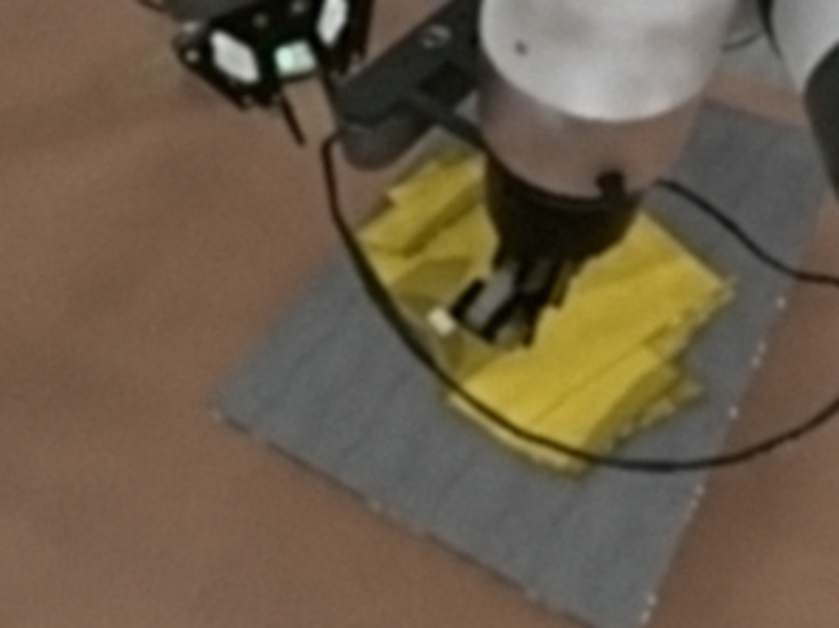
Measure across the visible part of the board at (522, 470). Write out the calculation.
Physical span ≈ 35.8 cm
Edges: (272, 326), (672, 557)
Apparent span = √((672 − 272)² + (557 − 326)²) = 462 px
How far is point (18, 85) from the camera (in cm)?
104.9
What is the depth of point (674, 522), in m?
0.572
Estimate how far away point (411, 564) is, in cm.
65.4
